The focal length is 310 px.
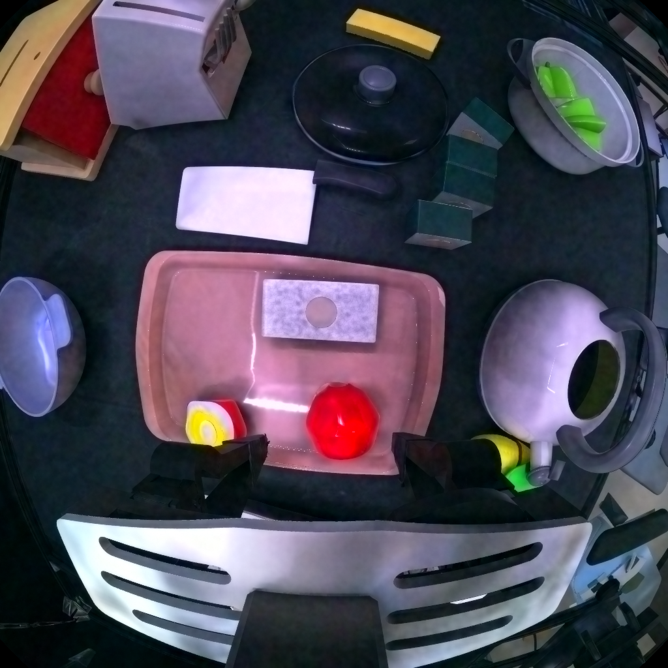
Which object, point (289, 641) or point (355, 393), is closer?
point (289, 641)

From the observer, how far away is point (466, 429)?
8.78 inches

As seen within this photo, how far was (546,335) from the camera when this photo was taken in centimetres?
15.5

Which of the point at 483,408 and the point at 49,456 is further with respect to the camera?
the point at 49,456

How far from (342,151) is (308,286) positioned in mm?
100

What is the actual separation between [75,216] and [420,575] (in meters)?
0.350

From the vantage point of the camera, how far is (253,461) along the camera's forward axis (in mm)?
144

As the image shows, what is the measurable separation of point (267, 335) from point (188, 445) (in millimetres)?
100

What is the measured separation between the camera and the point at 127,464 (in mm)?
235

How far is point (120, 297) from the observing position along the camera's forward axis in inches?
8.45

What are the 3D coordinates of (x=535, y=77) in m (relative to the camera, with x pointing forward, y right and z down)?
(0.130, 0.138, -0.176)

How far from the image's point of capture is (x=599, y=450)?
226mm

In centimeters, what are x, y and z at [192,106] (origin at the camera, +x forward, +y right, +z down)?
(16.6, -10.2, -16.3)

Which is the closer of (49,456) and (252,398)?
(252,398)

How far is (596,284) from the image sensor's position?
20.5 centimetres

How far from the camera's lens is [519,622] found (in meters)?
0.052

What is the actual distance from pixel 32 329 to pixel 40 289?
0.317 ft
